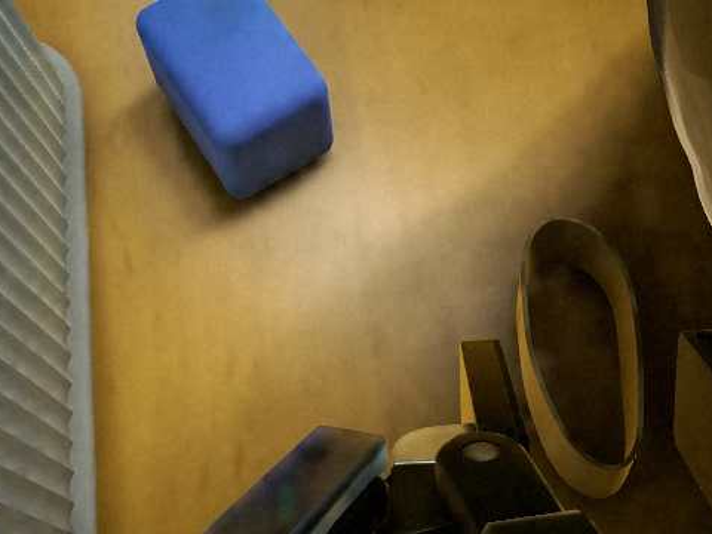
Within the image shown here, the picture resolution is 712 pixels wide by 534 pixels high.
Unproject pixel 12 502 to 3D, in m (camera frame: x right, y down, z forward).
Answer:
(-0.059, 0.040, 0.169)

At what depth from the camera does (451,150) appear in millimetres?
233

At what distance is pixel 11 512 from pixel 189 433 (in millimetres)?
47

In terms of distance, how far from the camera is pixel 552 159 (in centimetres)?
23.0

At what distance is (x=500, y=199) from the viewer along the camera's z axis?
22.7 cm

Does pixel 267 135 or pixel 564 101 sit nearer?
pixel 267 135

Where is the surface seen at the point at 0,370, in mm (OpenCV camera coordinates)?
(-62, 18, 174)

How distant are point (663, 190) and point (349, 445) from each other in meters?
0.13

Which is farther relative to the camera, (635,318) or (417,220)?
(417,220)

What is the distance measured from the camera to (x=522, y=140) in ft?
0.77

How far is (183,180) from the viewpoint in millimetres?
234

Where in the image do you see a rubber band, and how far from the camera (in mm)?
(574, 242), 213 mm

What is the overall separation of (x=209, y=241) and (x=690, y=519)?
11.9cm

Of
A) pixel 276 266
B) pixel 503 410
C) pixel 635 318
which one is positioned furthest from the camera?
pixel 276 266

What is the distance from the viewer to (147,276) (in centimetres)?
22.4

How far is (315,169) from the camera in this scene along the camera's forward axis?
0.765 feet

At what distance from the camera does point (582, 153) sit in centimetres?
23.1

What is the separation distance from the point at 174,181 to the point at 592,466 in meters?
0.12
